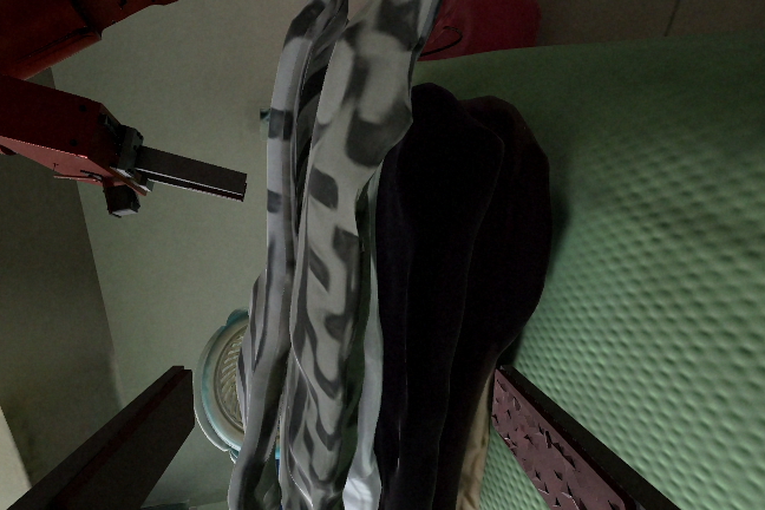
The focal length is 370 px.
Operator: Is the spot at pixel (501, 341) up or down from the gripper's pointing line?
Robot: down
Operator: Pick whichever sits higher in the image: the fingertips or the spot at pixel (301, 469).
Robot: The fingertips.
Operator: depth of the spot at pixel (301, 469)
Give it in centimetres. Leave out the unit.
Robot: 19.5
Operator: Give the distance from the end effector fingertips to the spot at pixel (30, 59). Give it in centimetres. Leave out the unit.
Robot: 42.2
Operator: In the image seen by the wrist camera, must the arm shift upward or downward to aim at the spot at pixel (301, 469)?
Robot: down
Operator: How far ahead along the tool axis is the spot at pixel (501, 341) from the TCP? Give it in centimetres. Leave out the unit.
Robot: 10.0
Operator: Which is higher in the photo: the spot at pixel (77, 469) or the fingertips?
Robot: The fingertips.
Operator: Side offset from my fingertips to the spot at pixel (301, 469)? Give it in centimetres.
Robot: 2.1 to the left
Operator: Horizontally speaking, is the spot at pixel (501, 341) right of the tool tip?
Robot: Yes.
